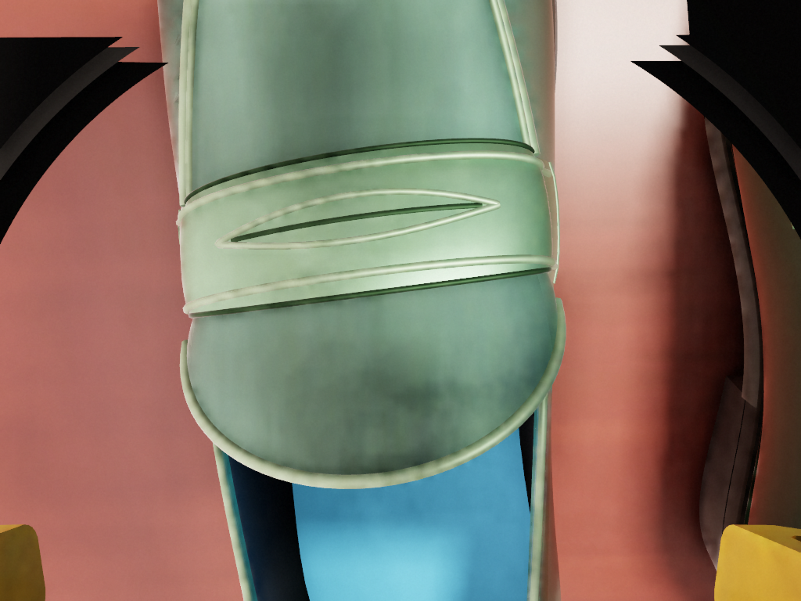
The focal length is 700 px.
Moving straight along its axis, the tool tip reaches the level of the spot at pixel (x=332, y=397) after 3.6 centimetres.
The spot at pixel (x=624, y=114) is at a depth of 19.1 centimetres.
Measured sideways from the fingers, the position of the spot at pixel (x=624, y=114) is 6.5 centimetres to the right.
The spot at pixel (x=393, y=62) sits 9.4 centimetres from the gripper's fingertips.
Aiming the tool tip at the spot at pixel (x=332, y=397) without moving forward requires 0.9 centimetres to the left and 0.9 centimetres up.
The up/down offset of the spot at pixel (x=624, y=114) from the tool axis, in the gripper frame, is 5.8 centimetres up.
